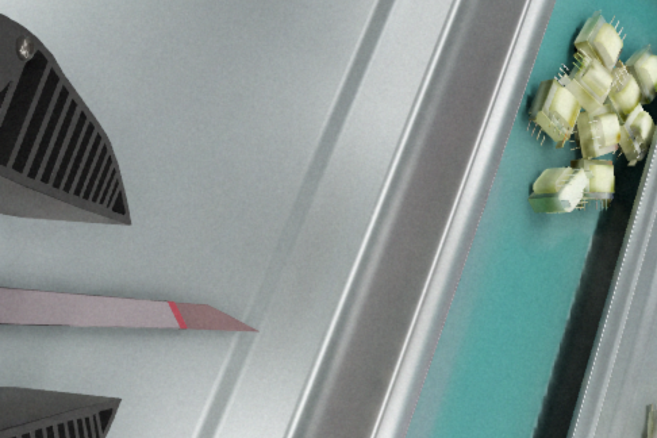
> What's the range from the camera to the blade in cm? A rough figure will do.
20 cm
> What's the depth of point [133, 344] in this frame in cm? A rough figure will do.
22 cm
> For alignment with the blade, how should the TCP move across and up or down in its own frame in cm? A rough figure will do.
2 cm left; 0 cm down
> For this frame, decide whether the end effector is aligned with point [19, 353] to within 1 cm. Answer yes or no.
No
